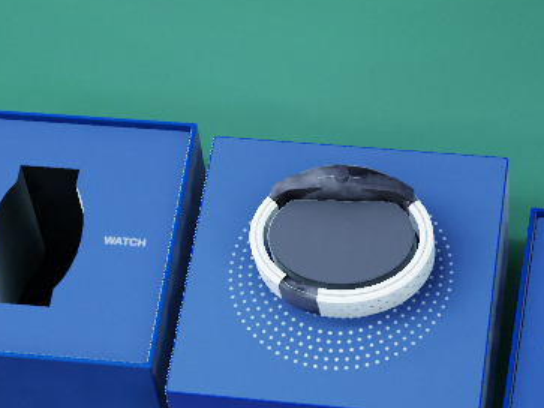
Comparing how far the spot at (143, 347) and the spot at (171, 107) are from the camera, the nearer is the spot at (143, 347).
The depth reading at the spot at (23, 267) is 1065 mm.
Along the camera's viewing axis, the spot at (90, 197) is 1016 mm out.
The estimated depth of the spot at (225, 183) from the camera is 1009 mm.
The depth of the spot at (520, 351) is 959 mm.
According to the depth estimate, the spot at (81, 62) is 1147 mm from the camera.
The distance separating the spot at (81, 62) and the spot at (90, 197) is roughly 147 mm.
